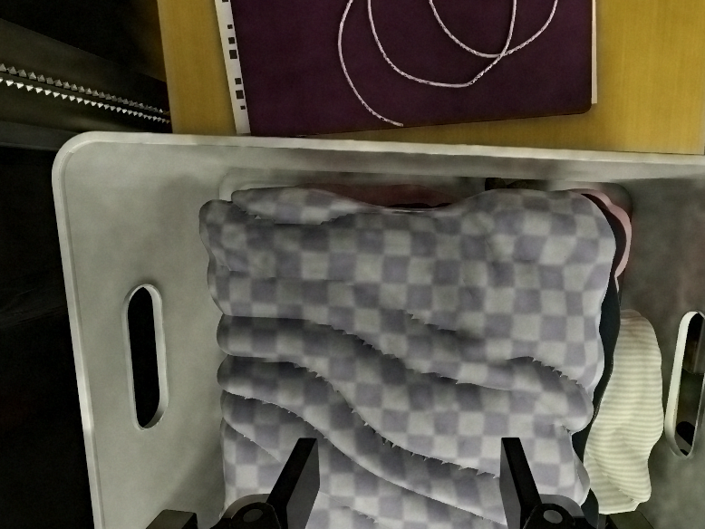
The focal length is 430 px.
Could you check which is nearer to the camera, the spot at <371, 223> or the spot at <650, 190>? Answer in a sentence.
=> The spot at <371, 223> is closer to the camera.
depth from camera for the spot at <391, 126>
(in millimetres) Tell me briefly.
=> Maybe 366 millimetres.
Estimate the camera's range to the spot at <593, 430>. (in millimetres) Tell me briefly.
=> 266 millimetres from the camera.
closest to cam between the spot at <281, 271> and the spot at <116, 456>? Answer in a sentence.
=> It looks like the spot at <281, 271> is nearer.
What's the range from the camera to the spot at <92, 187> in millimetres? Tell me briefly.
=> Roughly 280 millimetres from the viewpoint.
